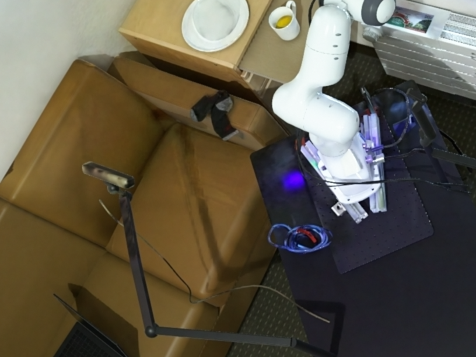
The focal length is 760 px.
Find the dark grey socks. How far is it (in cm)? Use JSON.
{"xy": [223, 104], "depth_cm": 263.2}
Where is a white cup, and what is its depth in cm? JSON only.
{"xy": [288, 35], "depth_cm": 265.9}
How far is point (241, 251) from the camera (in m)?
2.78
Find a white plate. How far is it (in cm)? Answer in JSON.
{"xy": [212, 11], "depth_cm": 280.2}
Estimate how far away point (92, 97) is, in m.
2.74
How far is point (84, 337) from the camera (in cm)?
271.1
